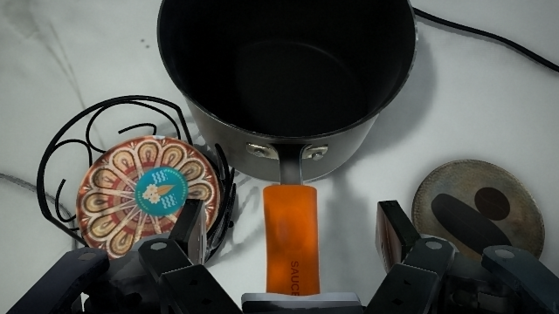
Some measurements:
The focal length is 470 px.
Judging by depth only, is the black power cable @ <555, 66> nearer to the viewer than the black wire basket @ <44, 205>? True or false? False
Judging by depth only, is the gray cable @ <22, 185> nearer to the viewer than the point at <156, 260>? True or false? False
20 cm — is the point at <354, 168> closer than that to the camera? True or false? False
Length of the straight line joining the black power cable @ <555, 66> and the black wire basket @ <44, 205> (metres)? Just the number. 0.432
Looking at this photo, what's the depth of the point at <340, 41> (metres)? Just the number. 0.408
